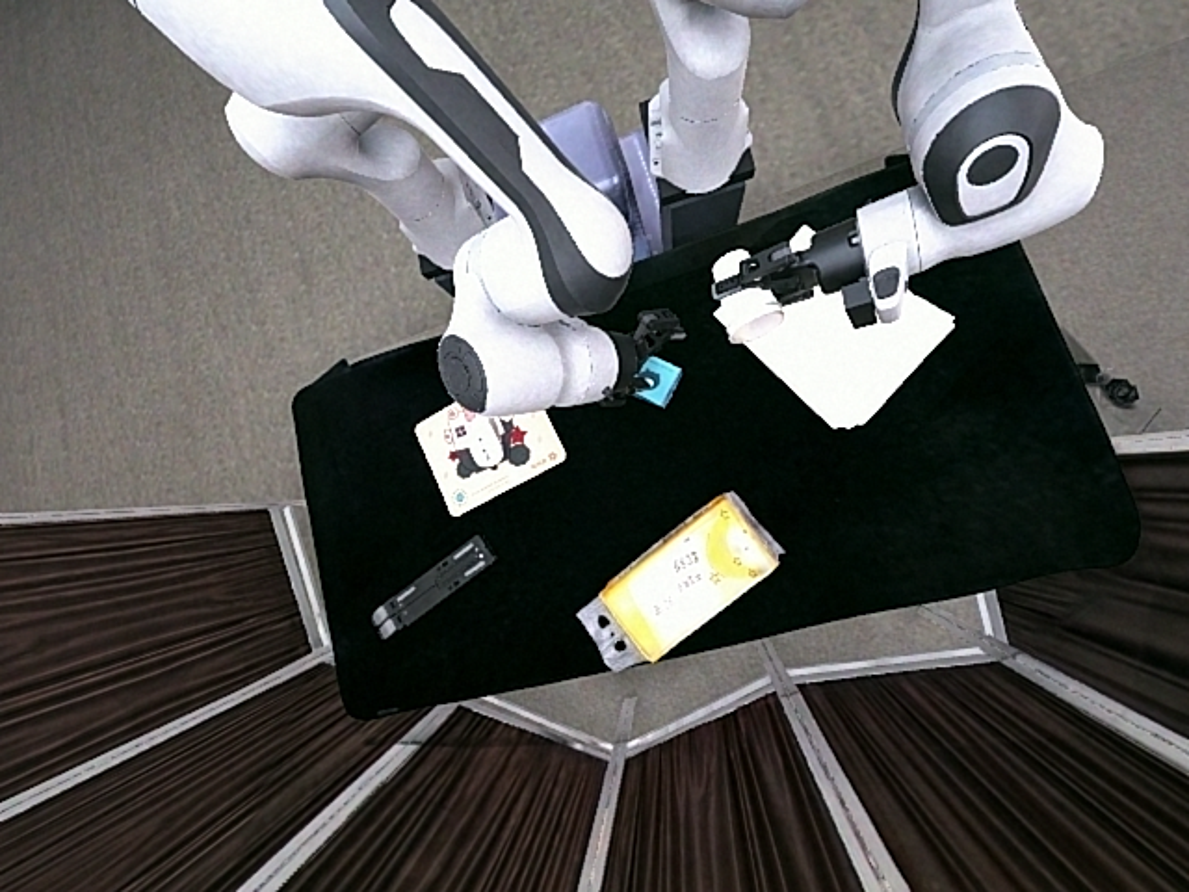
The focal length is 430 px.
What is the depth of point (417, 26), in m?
0.248
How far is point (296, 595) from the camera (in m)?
1.364
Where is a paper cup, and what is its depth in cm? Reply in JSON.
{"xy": [745, 331], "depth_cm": 60.1}
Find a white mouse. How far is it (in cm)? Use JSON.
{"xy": [483, 430], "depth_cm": 80.8}
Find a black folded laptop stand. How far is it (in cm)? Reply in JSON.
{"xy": [470, 558], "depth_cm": 81.2}
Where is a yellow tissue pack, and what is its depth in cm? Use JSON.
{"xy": [656, 619], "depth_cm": 67.0}
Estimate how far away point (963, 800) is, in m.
0.669
